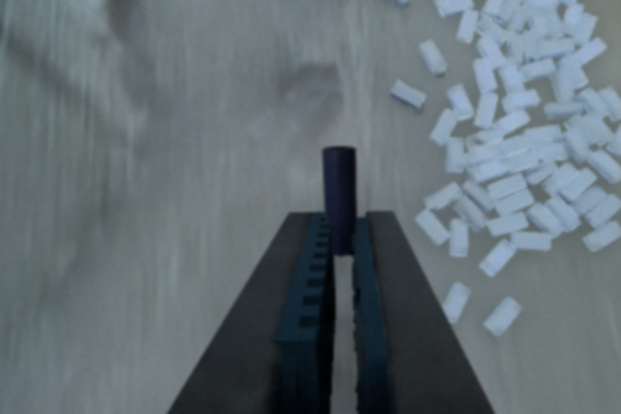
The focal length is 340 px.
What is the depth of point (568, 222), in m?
0.120
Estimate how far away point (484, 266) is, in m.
0.116
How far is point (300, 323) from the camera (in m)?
0.037
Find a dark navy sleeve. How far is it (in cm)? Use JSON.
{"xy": [338, 166], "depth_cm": 6.1}
